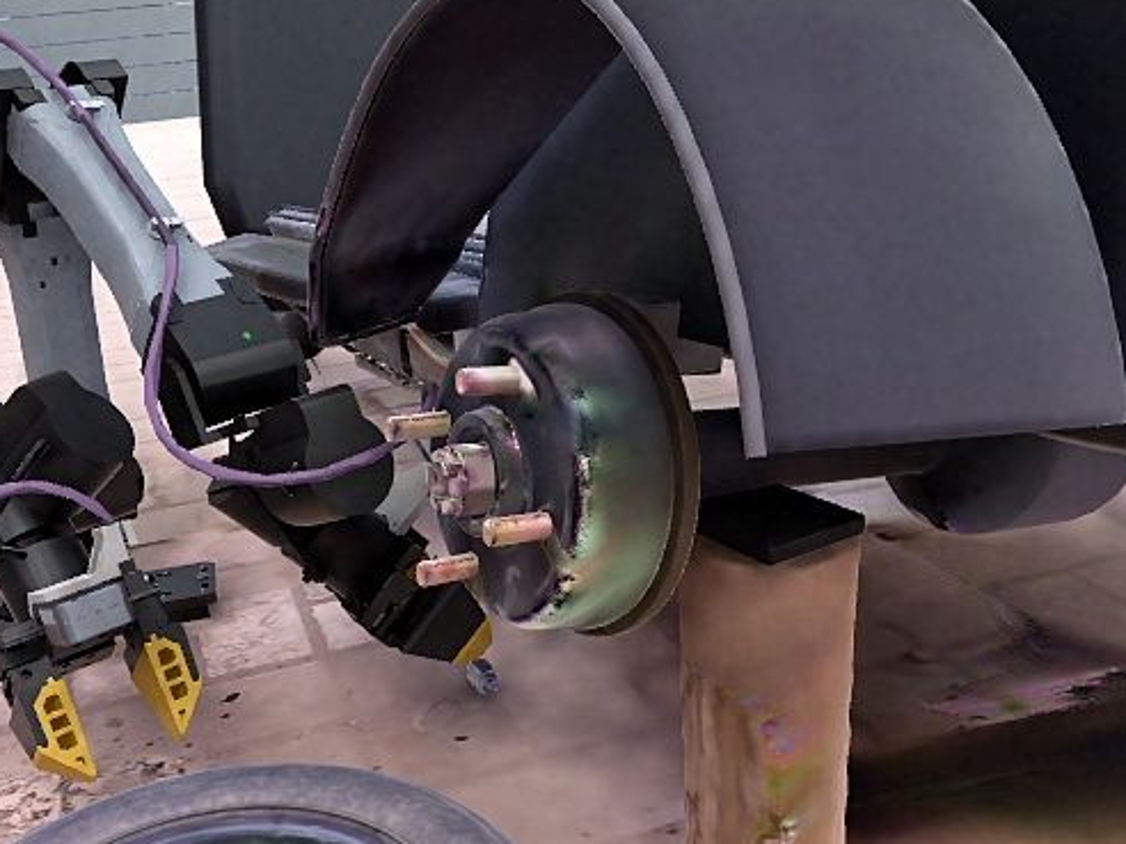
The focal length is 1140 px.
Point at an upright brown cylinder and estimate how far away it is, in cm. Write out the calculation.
Pixel: (744, 733)
Endpoints: (682, 724), (848, 726)
Apparent span = √((848 - 682)² + (726 - 724)²) = 166 px
Real span ≈ 8.2 cm
Depth = focal length · real span / apparent span = 1140 · 8.2 / 166 = 56.3 cm
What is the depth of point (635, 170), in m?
0.545
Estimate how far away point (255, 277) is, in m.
0.890
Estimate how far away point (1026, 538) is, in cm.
97.9
